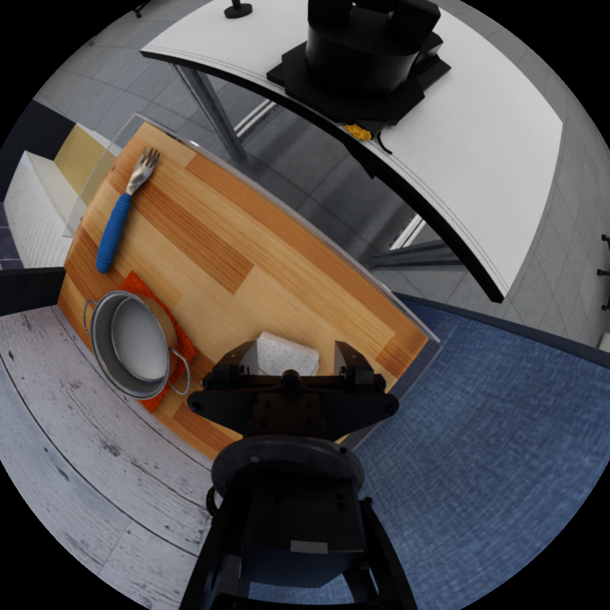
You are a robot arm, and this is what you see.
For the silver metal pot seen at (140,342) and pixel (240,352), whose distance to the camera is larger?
the silver metal pot seen at (140,342)
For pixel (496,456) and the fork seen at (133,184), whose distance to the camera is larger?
the fork seen at (133,184)
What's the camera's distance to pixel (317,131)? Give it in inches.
26.5 inches
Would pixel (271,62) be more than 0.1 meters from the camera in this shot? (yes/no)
yes
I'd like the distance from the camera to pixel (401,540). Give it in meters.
0.084 meters
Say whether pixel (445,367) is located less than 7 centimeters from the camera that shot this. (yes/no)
no
